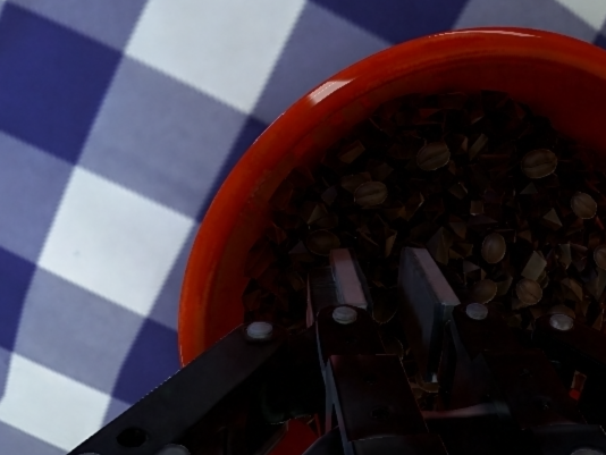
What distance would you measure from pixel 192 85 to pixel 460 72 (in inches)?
3.18

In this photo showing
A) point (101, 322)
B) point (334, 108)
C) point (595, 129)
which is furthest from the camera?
point (101, 322)

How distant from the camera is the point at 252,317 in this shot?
0.18 m

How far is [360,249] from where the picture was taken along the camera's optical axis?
0.17m

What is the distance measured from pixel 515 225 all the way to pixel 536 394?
9.3cm

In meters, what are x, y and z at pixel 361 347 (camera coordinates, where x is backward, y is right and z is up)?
(-0.114, 0.011, -0.023)

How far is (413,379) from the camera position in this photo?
0.617 ft

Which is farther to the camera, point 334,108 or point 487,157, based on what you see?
point 487,157

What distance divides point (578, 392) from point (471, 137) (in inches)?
4.05

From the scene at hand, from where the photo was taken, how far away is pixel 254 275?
0.567 feet

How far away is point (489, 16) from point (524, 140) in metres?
0.04

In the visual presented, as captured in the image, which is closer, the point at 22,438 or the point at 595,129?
the point at 595,129

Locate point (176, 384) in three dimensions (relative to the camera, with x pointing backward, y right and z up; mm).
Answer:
(-101, -22, -27)

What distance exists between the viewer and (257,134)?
0.610 feet

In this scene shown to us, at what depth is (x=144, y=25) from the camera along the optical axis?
0.17 metres

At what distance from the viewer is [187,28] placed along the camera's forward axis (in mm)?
173

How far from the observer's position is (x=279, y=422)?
11.9 cm
